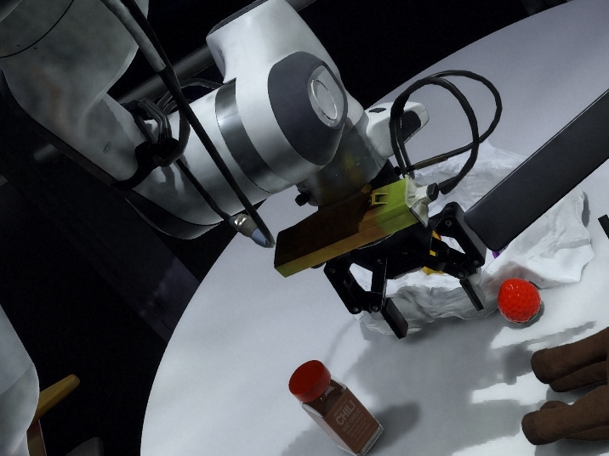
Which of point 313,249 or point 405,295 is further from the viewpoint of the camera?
point 405,295

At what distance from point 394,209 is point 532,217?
284mm

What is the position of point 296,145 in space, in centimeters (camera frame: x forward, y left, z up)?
(76.9, 0.6, 6.1)

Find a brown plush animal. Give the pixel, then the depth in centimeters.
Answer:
(604, 361), 92.4 centimeters

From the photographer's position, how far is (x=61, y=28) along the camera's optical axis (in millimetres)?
584

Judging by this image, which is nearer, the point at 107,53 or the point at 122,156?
the point at 107,53

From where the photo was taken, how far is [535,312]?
1.064m

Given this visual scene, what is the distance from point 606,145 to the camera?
532mm

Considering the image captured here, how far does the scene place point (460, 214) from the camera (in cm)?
92.1

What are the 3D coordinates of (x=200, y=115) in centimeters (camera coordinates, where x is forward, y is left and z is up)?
(79.6, 8.0, 8.6)

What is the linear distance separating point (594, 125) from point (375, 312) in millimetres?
482

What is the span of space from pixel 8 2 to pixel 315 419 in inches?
28.02

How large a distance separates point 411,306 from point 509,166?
8.07 inches

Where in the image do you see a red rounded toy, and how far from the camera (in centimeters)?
[518, 309], 105.7 centimeters

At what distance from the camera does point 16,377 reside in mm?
430

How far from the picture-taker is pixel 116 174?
773mm

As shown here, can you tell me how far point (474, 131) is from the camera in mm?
786

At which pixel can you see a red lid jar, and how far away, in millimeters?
(344,408), 1054 millimeters

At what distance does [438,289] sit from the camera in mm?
1131

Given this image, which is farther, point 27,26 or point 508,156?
point 508,156
